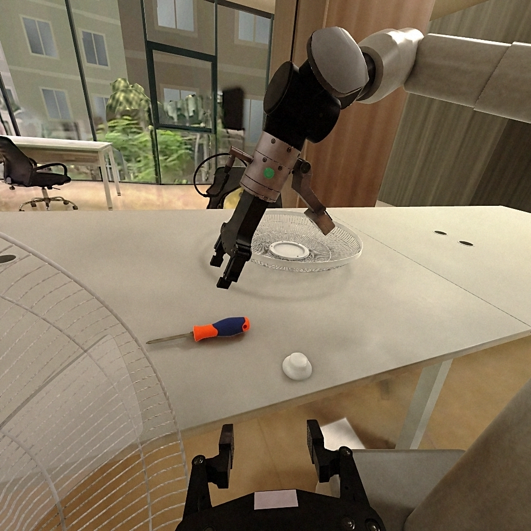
Query: To line the hand up with the white fan stand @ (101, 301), how far left or right, and how far up or down?
Result: 139 millimetres to the left, 83 millimetres up
Query: Would the gripper still be short of the white fan stand after advancing 90 millimetres in the direction it points? Reply YES or NO.
Result: NO
Query: how much left or right till im lined up with pixel (194, 407)
Result: 98 millimetres to the left
Query: By how much, and which way, is the white blade cap @ (301, 367) off to the side of the gripper?
Result: 65 millimetres to the right
Query: Move the jaws to point at pixel (318, 100): how far each way?
Result: 63 millimetres to the right, 294 millimetres up
Query: tcp to the white blade cap @ (301, 367) along the approach axis, how far
Result: 234 millimetres
